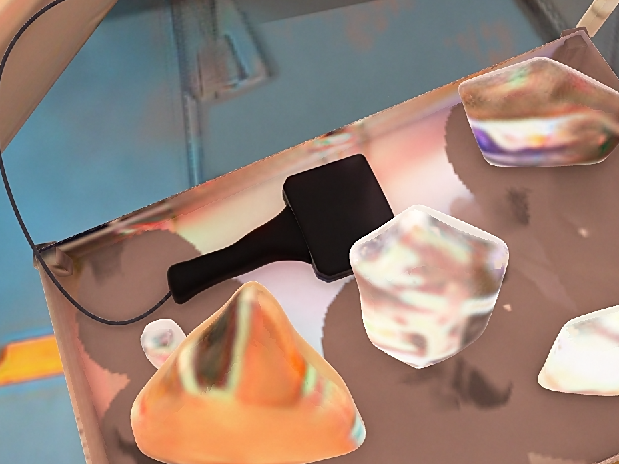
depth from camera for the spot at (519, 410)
25.9 inches

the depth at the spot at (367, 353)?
27.4 inches

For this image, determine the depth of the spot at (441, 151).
30.4 inches

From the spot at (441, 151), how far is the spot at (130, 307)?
14.9 inches

